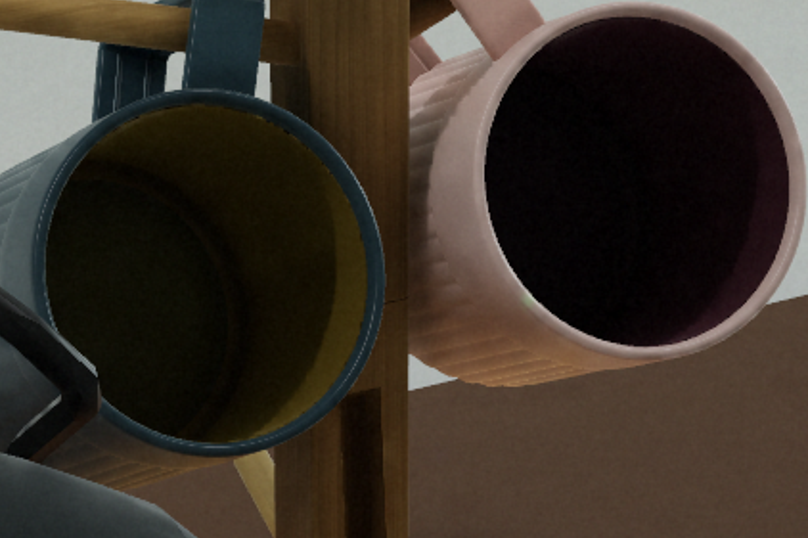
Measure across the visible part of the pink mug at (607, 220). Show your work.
Actual size ≈ 8.2 cm
Edge pixels: (607, 369), (609, 2)
Apparent size = sqrt((609 - 607)^2 + (369 - 2)^2) = 367 px
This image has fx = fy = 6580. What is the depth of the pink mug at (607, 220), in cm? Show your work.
Distance from the camera = focal length * actual size / apparent size = 6580 * 8.2 / 367 = 147.0 cm
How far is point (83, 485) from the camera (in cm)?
65.1
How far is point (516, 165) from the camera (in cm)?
155.6
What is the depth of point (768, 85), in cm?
148.3
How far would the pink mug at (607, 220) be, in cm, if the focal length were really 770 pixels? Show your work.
Distance from the camera = focal length * actual size / apparent size = 770 * 8.2 / 367 = 17.2 cm
